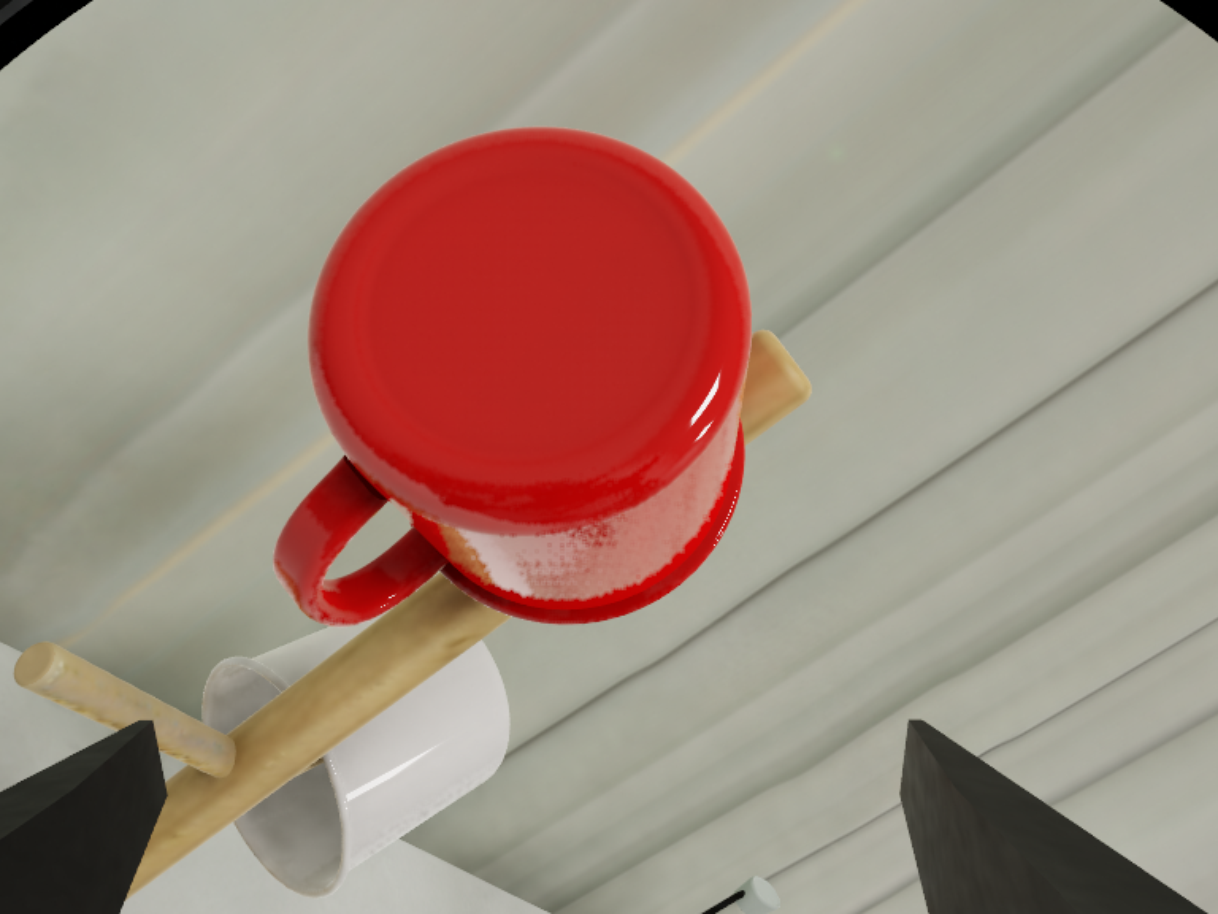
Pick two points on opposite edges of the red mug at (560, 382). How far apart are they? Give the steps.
Real size: about 6.3 cm
Edges: (309, 369), (743, 392)
Size in pixels = sqrt((743 - 309)^2 + (392 - 369)^2) = 435 px
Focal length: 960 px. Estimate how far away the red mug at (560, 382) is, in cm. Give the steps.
Depth = focal length * real size / size in pixels = 960 * 6.3 / 435 = 13.9 cm
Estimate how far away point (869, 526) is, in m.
0.46
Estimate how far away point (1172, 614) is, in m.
0.56
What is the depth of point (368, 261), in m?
0.14
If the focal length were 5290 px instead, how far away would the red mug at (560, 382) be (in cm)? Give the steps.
Depth = focal length * real size / size in pixels = 5290 * 6.3 / 435 = 76.6 cm
